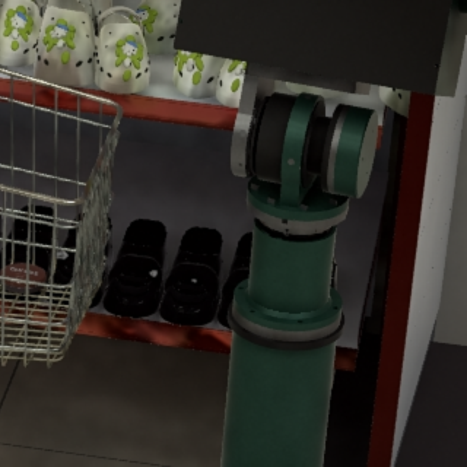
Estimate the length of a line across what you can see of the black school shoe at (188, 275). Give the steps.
True size ≈ 7.8 cm
Opposite edges: (169, 272), (221, 282)
Size in the image = sqrt((221 - 169)^2 + (282 - 272)^2) = 53 px
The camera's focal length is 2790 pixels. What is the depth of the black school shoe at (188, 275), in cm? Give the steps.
Distance from the camera = focal length * true size / size in the image = 2790 * 7.8 / 53 = 410.6 cm
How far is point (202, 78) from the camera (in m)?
3.93
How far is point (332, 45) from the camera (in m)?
3.25
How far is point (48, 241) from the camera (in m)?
4.17
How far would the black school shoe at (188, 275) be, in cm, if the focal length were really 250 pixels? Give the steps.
Distance from the camera = focal length * true size / size in the image = 250 * 7.8 / 53 = 36.8 cm
